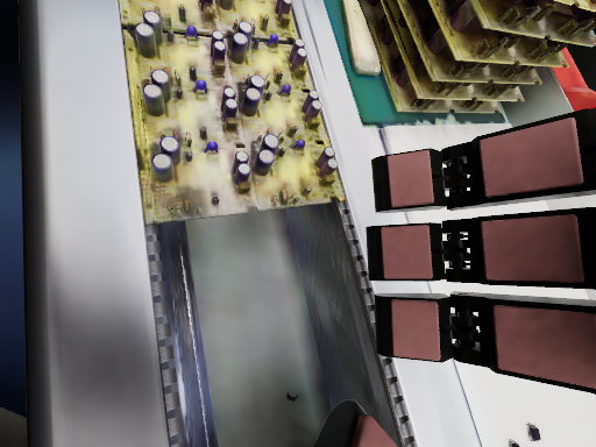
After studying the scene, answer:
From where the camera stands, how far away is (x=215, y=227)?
13.09 inches

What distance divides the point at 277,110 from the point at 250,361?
24.1 centimetres

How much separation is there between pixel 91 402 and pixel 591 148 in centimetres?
24.4

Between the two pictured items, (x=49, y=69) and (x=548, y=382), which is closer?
(x=548, y=382)

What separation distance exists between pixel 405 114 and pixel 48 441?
0.340 m

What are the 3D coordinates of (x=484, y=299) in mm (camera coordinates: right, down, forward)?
(76, 31, 123)

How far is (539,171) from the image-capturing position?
4.29 inches

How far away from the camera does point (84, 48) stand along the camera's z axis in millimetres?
208

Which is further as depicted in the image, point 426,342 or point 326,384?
point 326,384

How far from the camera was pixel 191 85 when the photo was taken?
0.228 meters

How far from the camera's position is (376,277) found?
0.460 ft

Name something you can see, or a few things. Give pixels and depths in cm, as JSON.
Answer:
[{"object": "yellow circuit board", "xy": [274, 120], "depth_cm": 24.2}, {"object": "green mat", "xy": [369, 103], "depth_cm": 28.0}, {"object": "cream flat brush", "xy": [367, 55], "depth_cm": 28.5}]

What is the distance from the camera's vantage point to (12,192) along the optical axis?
0.877 metres

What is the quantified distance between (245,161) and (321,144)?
77mm

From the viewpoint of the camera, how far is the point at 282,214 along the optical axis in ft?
1.189

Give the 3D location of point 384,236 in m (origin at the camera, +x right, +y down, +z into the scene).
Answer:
(0.040, 0.006, 0.138)

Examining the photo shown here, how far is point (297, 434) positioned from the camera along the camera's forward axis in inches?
11.71

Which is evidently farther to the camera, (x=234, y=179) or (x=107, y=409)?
(x=234, y=179)
